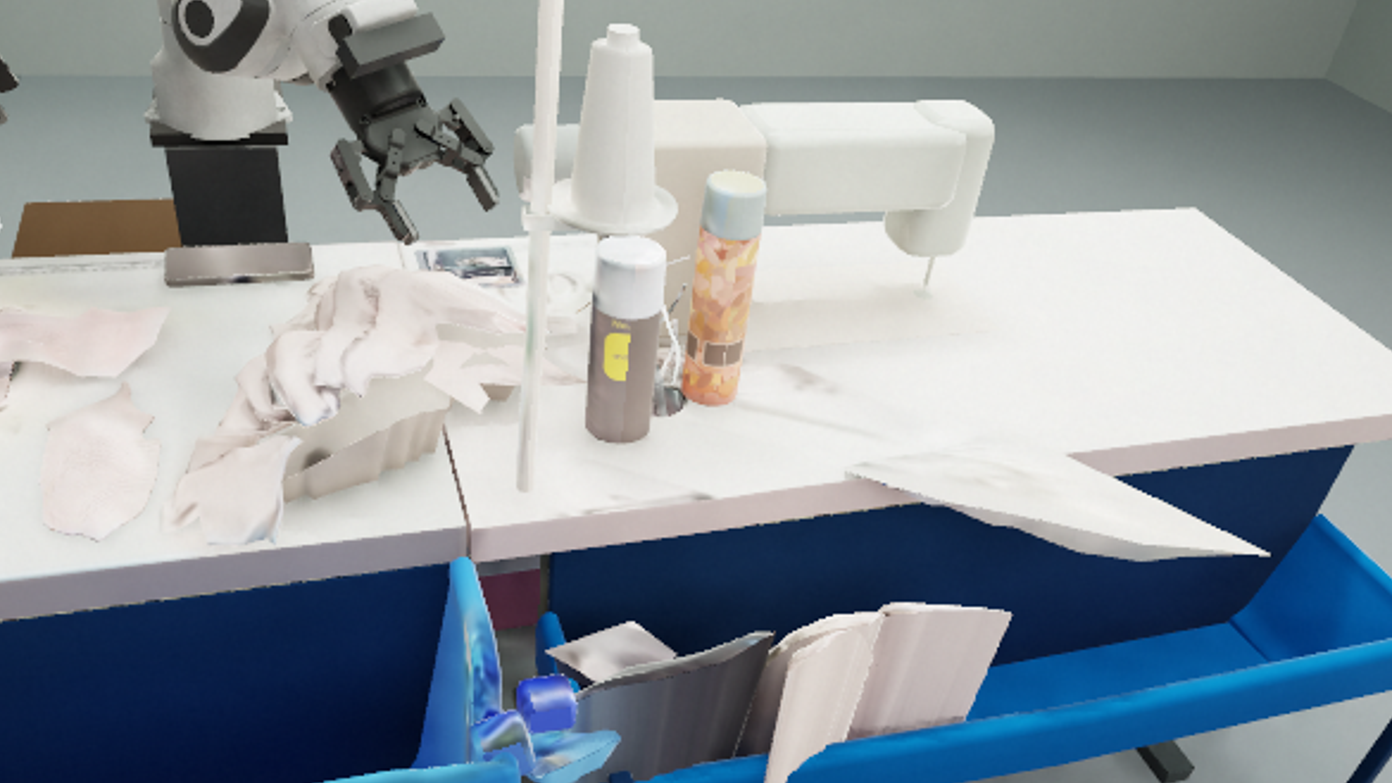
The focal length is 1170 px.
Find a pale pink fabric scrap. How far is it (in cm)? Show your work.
Position in the image: (103, 493)
Opposite edges: (45, 453), (156, 467)
Apparent size = √((156 - 45)² + (467 - 453)²) = 112 px
True size ≈ 9.7 cm
Depth = focal length × true size / apparent size = 1170 × 9.7 / 112 = 101.3 cm
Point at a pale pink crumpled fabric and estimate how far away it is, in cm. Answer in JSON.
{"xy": [393, 341], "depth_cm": 107.8}
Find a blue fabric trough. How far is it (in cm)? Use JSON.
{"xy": [289, 743], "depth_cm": 112.7}
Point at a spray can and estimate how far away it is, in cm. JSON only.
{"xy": [703, 360], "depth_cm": 119.4}
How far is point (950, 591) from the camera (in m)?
1.321
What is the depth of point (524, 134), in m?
1.173
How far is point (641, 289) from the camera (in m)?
1.053
